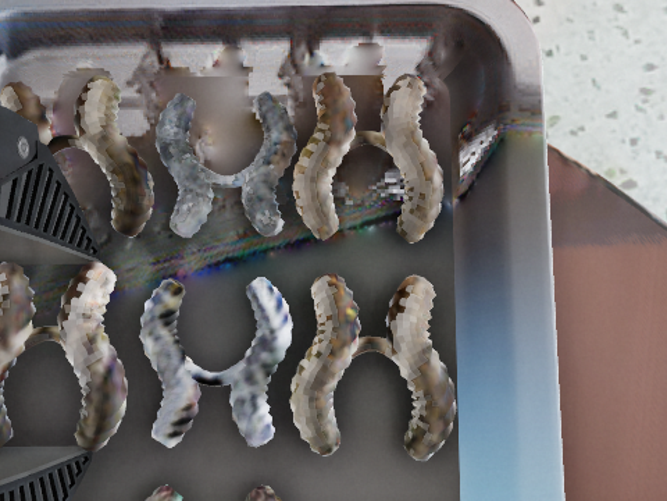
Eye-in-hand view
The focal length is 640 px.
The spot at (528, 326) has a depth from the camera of 189 millimeters.
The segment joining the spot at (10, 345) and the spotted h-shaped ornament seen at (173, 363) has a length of 46 millimeters.
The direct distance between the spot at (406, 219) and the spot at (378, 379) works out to 51 millimeters.
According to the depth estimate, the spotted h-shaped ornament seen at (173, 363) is 199 millimeters from the camera.
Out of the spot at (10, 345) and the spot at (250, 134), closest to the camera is the spot at (10, 345).
